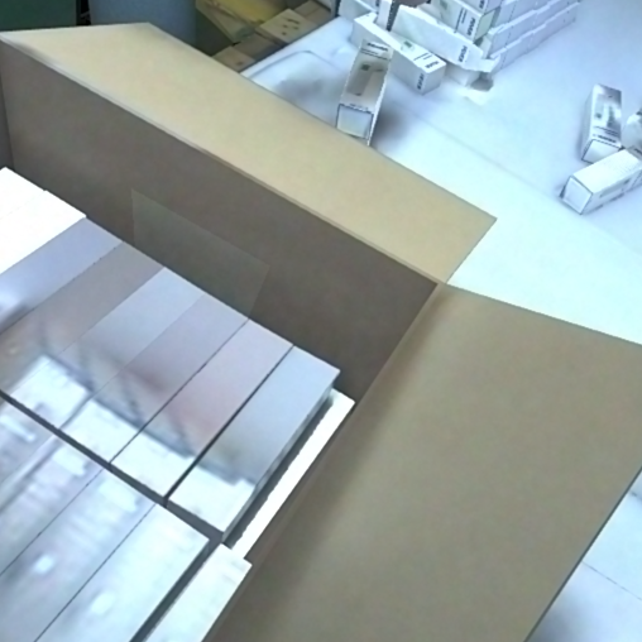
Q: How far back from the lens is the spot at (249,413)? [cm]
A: 56.5 cm
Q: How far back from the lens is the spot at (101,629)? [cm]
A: 47.7 cm
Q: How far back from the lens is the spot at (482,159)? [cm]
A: 97.0 cm
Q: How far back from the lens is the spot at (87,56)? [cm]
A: 63.2 cm
